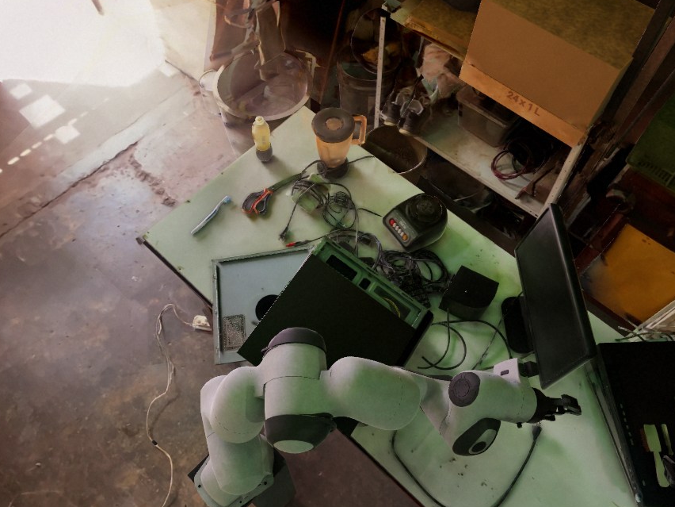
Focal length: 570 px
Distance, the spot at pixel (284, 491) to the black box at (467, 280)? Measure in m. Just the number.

0.96

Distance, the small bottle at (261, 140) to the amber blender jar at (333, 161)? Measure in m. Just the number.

0.26

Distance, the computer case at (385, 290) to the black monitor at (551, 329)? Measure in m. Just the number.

0.45

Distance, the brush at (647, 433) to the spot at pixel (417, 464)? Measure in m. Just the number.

0.59

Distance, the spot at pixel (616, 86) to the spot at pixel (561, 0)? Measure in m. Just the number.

0.33

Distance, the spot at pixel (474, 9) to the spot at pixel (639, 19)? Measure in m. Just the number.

0.55

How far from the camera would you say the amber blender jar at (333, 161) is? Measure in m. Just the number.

1.95

